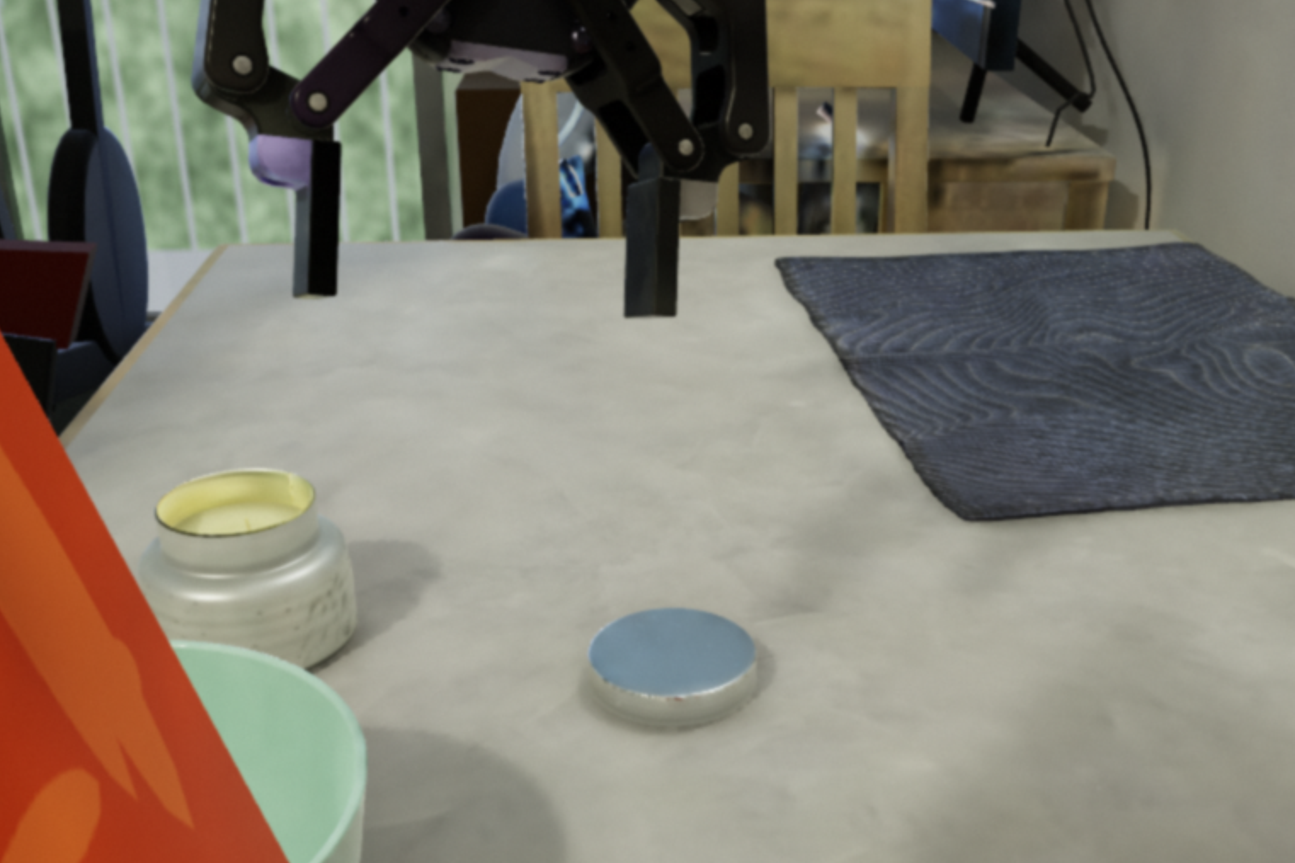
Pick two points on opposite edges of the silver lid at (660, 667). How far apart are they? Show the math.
Actual span ≈ 6.2 cm
Opposite edges: (589, 667), (755, 667)
Apparent span = 755 - 589 = 166 px
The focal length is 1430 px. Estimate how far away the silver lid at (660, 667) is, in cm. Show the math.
Depth = focal length × actual span / apparent span = 1430 × 6.2 / 166 = 53.4 cm
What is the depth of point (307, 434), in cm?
75.6
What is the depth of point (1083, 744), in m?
0.509
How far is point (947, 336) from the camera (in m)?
0.899
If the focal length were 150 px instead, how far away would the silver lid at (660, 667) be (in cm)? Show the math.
Depth = focal length × actual span / apparent span = 150 × 6.2 / 166 = 5.6 cm
